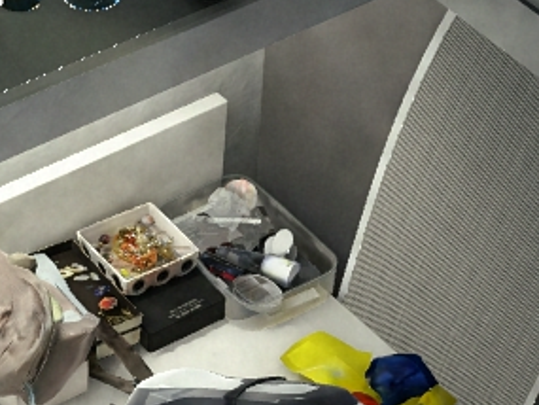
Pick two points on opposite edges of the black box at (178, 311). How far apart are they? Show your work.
Actual size ≈ 7.0 cm
Edges: (167, 282), (187, 334)
Apparent size = √((187 - 167)² + (334 - 282)²) = 56 px
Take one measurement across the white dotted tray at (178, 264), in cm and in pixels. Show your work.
Actual size ≈ 11.4 cm
Edges: (97, 266), (181, 231)
Apparent size = √((181 - 97)² + (266 - 231)²) = 91 px
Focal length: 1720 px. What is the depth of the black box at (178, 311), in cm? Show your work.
Depth = focal length × actual size / apparent size = 1720 × 7.0 / 56 = 215.0 cm
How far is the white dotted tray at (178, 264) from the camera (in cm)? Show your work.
Depth = focal length × actual size / apparent size = 1720 × 11.4 / 91 = 215.5 cm
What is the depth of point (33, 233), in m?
2.042
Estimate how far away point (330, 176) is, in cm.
206.3
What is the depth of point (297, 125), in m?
2.078
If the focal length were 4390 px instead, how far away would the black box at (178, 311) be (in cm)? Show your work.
Depth = focal length × actual size / apparent size = 4390 × 7.0 / 56 = 548.8 cm
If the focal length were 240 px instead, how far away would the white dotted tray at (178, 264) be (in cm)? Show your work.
Depth = focal length × actual size / apparent size = 240 × 11.4 / 91 = 30.1 cm
